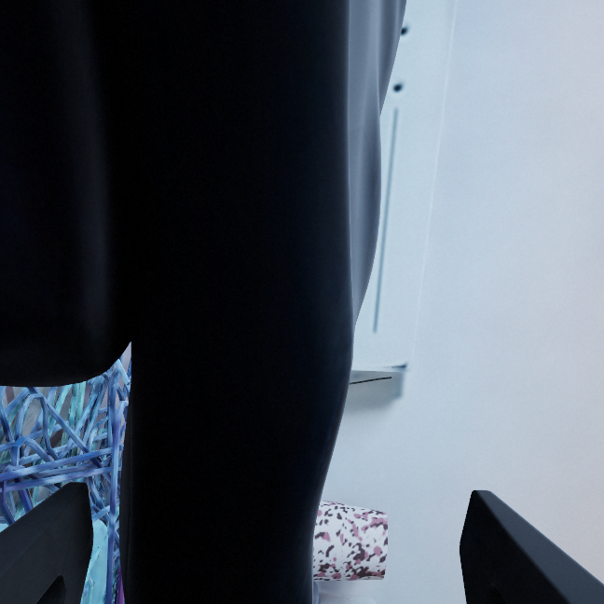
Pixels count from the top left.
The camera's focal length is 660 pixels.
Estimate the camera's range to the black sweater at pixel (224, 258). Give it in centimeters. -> ~9 cm
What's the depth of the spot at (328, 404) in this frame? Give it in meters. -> ~0.10 m
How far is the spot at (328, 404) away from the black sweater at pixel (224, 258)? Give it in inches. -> ~1 in
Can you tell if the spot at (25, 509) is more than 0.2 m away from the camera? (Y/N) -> Y
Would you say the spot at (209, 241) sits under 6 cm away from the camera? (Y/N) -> N
